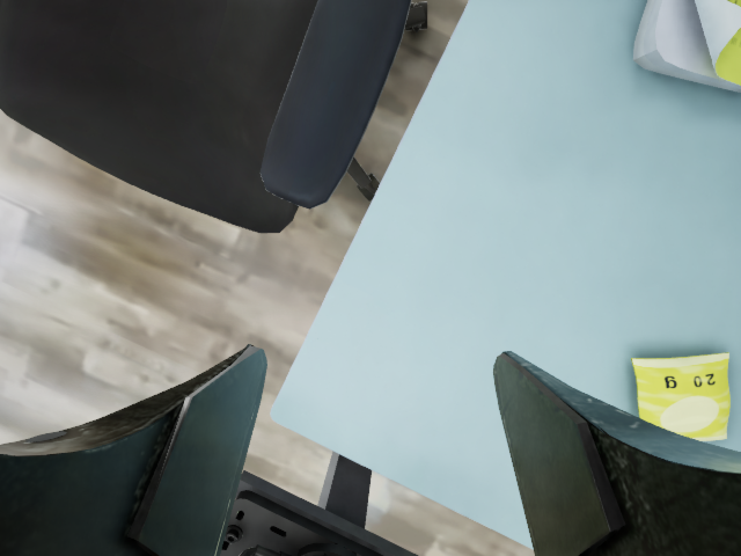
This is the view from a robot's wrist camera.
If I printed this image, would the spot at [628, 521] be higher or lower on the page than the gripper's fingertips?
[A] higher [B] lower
B
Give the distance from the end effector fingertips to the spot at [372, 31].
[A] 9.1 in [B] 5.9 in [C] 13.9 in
C
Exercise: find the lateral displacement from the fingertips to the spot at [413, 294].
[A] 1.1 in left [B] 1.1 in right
B
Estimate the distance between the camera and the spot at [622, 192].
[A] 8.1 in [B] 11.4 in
B
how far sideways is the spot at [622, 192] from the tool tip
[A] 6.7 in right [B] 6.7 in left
A
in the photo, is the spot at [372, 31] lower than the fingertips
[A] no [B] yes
A
